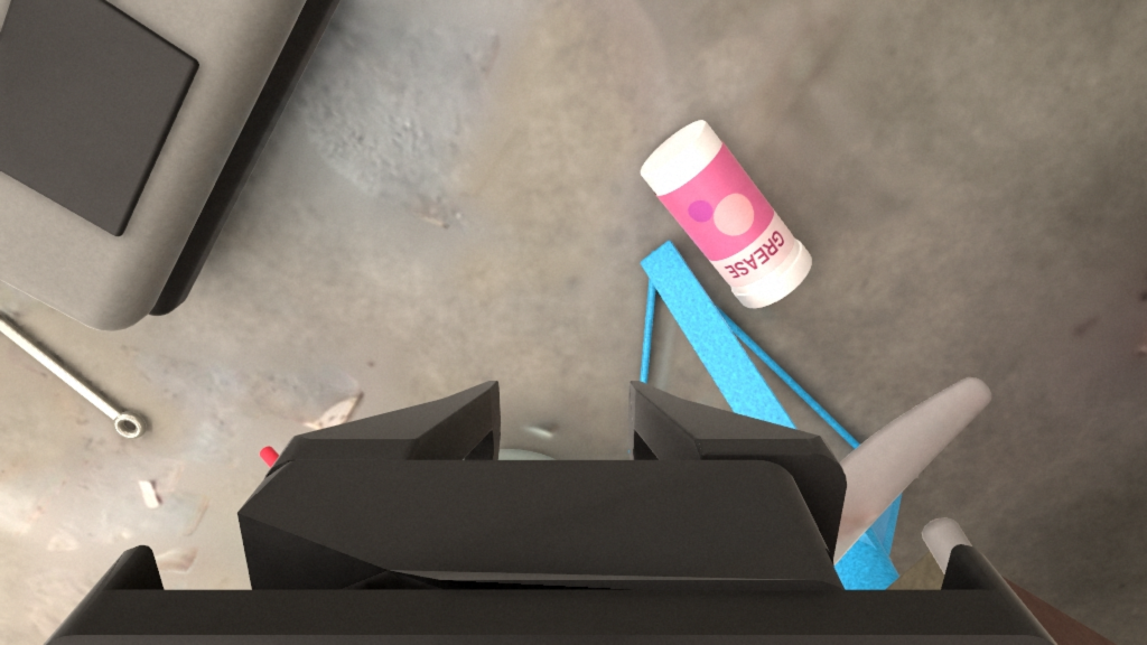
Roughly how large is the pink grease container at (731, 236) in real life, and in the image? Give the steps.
Physical size ≈ 22.6 cm
Edges: (667, 140), (787, 294)
Size in the image = √((787 − 667)² + (294 − 140)²) = 195 px
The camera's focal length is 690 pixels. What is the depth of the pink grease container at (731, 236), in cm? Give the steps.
Depth = focal length × physical size ÷ size in the image = 690 × 22.6 ÷ 195 = 80.0 cm
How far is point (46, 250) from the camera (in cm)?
68.8
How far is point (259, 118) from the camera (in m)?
0.723
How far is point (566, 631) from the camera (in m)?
0.067
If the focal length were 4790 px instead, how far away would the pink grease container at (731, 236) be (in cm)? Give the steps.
Depth = focal length × physical size ÷ size in the image = 4790 × 22.6 ÷ 195 = 555.1 cm
